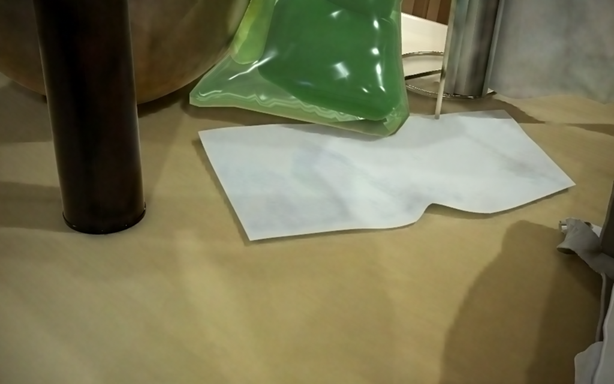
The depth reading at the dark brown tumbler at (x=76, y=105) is 44.2 centimetres.
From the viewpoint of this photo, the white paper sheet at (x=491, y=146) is 62.0 centimetres away.
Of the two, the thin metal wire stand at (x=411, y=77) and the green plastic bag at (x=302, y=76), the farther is the thin metal wire stand.
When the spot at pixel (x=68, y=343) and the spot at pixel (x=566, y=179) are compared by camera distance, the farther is the spot at pixel (x=566, y=179).
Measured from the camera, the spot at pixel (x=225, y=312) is 42.6 centimetres away.
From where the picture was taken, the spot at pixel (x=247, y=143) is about 60.1 centimetres away.
